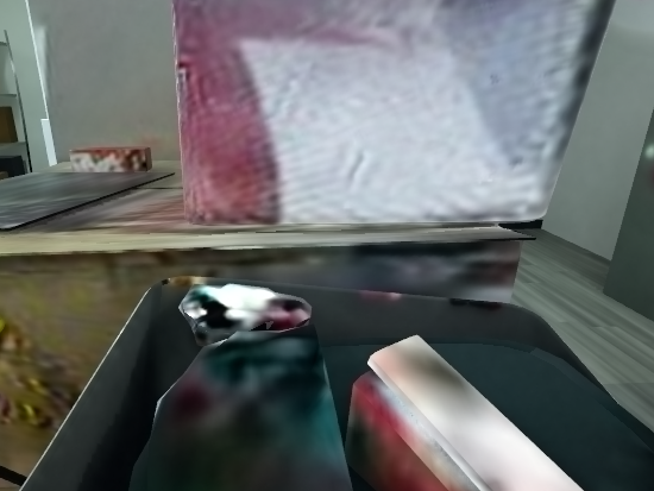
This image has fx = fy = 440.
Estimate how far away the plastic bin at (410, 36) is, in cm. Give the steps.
True size ≈ 43.1 cm
Edge pixels: (175, 70), (593, 70)
Size in the image = 593 - 175 = 418 px
Distance from the camera = focal length × true size / size in the image = 440 × 43.1 / 418 = 45.4 cm
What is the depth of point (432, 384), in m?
0.21
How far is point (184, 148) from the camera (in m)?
0.48
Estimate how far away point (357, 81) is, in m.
0.45
